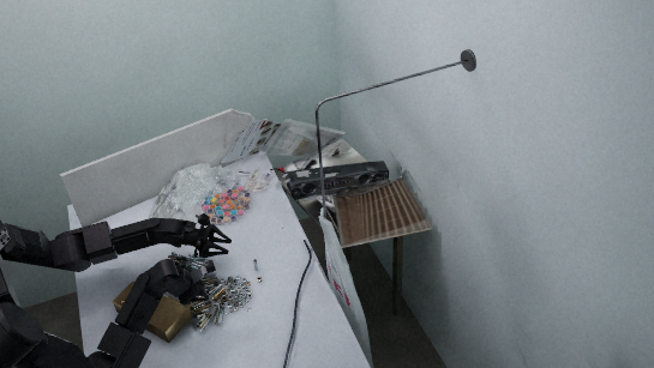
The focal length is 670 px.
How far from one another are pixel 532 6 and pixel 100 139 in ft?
5.944

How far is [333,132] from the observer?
106.94 inches

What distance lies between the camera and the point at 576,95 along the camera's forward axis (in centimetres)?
144.2

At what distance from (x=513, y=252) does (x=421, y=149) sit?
21.37 inches

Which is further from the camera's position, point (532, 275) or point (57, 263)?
point (57, 263)

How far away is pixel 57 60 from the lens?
2415mm

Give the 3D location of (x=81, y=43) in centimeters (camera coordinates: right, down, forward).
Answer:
(-88.4, -50.5, 241.1)

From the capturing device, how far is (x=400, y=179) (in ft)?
8.150

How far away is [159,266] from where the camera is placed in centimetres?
183.7

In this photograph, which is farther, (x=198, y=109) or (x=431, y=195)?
(x=198, y=109)

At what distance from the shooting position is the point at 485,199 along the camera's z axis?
6.479 ft

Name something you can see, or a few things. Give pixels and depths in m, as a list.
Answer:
- brown striped panel [382, 219]: 2.372 m
- black speaker [358, 175]: 2.454 m
- printed sheet [258, 133]: 2.554 m

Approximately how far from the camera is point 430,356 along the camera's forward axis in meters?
2.753

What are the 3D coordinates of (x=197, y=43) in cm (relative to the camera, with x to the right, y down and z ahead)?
(-49.8, -53.9, 258.5)

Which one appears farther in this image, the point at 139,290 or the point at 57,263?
the point at 57,263

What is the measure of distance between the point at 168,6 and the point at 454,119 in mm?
1145

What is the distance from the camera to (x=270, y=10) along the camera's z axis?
8.584 feet

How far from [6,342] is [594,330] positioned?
1.342m
